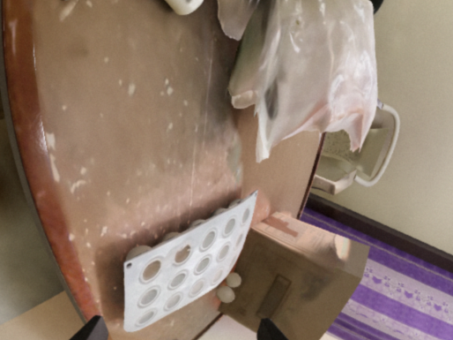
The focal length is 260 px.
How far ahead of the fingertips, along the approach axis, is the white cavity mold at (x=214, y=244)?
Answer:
273 mm
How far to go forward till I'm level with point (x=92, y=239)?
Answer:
159 mm
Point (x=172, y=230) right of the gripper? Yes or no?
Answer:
no
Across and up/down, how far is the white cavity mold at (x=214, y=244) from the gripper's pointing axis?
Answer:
right: 42 mm, then down: 170 mm
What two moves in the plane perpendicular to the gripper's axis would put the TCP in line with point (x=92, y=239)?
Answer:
left: 107 mm, then down: 79 mm
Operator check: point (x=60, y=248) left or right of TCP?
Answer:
left
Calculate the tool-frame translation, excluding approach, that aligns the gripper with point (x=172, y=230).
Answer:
left: 24 mm, then down: 130 mm
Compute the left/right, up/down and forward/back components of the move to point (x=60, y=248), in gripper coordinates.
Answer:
left: 133 mm, then down: 72 mm, then forward: 129 mm
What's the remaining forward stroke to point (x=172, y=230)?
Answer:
256 mm
